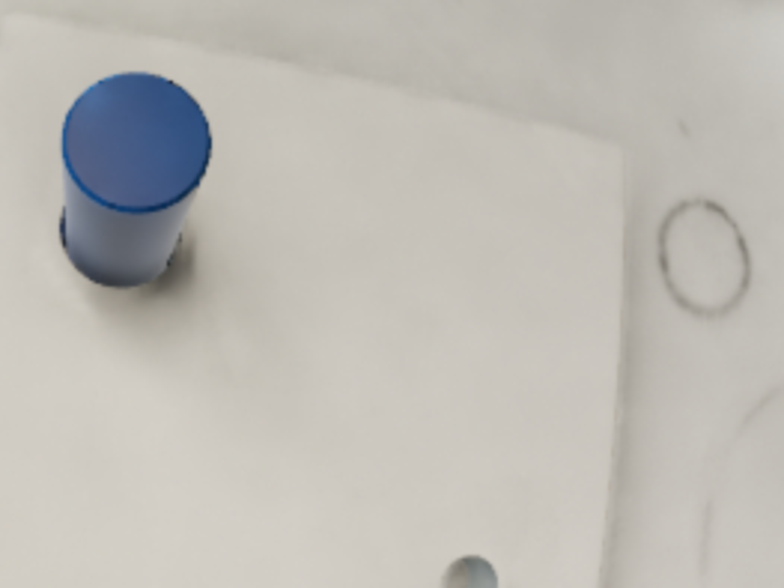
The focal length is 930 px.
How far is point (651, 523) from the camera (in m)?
0.153
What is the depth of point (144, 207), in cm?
9.4
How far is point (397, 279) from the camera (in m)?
0.137
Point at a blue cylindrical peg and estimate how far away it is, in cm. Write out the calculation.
Position in the image: (126, 165)
Opposite edges: (62, 179), (202, 179)
Size in the image = 202 - 62 = 140 px
True size ~ 1.5 cm
Distance from the camera = focal length * true size / size in the image = 930 * 1.5 / 140 = 10.0 cm
